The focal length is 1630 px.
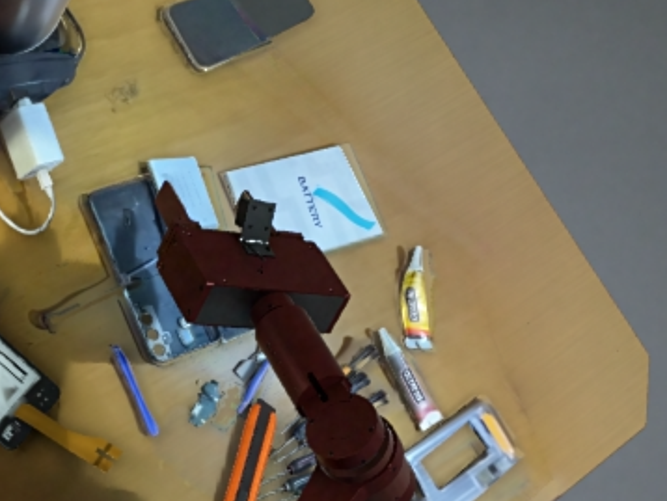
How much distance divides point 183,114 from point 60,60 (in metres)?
0.148

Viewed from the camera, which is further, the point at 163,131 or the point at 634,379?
the point at 634,379

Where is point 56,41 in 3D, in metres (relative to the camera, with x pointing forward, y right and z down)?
(1.530, -0.260, -0.196)

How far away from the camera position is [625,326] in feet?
5.681

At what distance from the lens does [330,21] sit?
168.8 cm

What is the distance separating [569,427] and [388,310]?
225mm

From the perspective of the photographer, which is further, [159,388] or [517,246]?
[517,246]

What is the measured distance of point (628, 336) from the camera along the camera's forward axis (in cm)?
173.0

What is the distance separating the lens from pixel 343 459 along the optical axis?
3.963ft

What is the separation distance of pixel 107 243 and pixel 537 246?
47.7 centimetres

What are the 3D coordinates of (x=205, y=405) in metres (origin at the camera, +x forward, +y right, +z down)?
(1.479, -0.116, 0.141)

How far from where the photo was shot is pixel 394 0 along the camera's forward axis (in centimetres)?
173.3

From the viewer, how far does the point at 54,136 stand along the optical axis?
1.447m

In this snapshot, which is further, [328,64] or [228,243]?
[328,64]

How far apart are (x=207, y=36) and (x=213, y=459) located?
42.0cm

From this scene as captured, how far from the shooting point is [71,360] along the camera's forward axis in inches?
56.59

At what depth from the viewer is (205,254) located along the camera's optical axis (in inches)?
51.44
